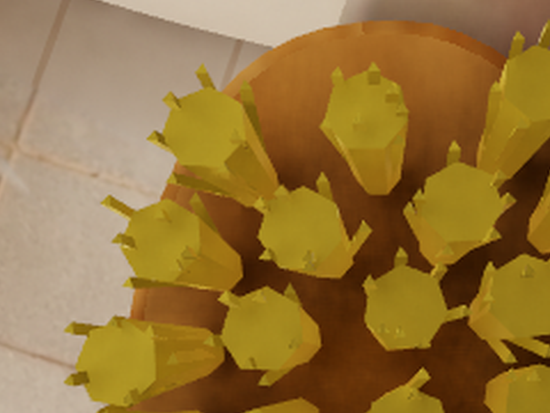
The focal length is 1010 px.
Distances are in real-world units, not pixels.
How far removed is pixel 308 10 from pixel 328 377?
2.865 ft

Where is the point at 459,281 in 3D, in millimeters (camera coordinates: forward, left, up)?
(104, -19, -8)

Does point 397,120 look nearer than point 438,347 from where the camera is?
Yes

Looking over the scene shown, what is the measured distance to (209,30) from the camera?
1.203 metres

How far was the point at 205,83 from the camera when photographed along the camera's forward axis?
0.085 m

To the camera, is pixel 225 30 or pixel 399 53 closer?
pixel 399 53

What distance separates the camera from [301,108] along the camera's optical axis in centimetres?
10.6

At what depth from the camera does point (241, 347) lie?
3.41 inches

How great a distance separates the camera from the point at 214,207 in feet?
0.350

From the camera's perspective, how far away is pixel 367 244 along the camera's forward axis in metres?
0.105

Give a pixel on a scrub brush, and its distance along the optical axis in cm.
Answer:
[422, 226], 8.8 cm

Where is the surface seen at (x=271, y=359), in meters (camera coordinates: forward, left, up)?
(0.086, 0.000, -0.013)

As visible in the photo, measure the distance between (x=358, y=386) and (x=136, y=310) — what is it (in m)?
0.024

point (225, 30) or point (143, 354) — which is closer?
point (143, 354)

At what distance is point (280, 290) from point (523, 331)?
0.101 ft

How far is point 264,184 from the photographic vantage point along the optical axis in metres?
0.099

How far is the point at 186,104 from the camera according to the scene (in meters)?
0.085
